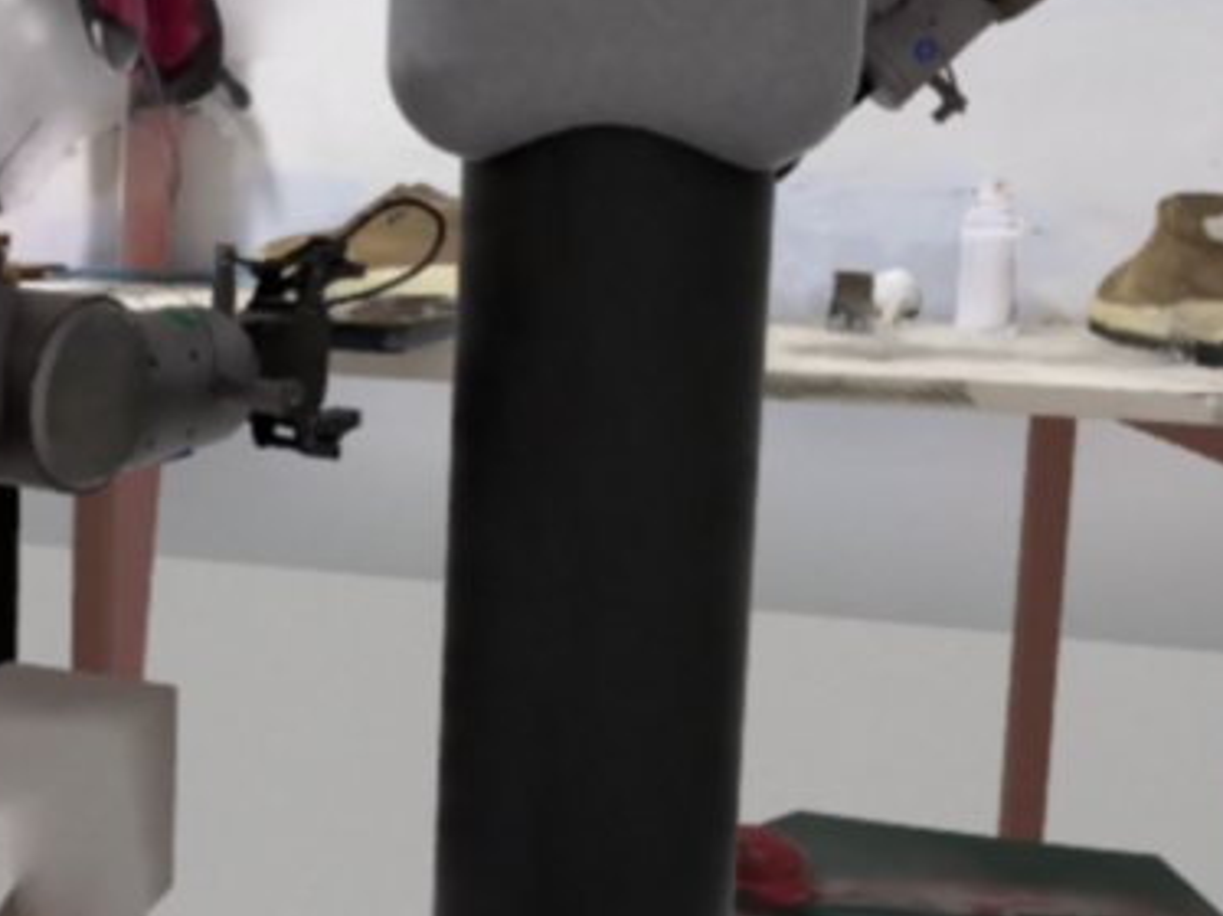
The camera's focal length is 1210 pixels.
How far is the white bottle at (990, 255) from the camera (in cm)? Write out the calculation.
Physical size ≈ 10.4 cm
Edge pixels: (985, 336), (993, 209)
Size in the image = √((993 - 985)² + (336 - 209)²) = 127 px
Depth = focal length · physical size / size in the image = 1210 · 10.4 / 127 = 99.1 cm
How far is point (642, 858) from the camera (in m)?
0.464
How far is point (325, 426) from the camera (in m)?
0.591
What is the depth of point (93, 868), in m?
0.930
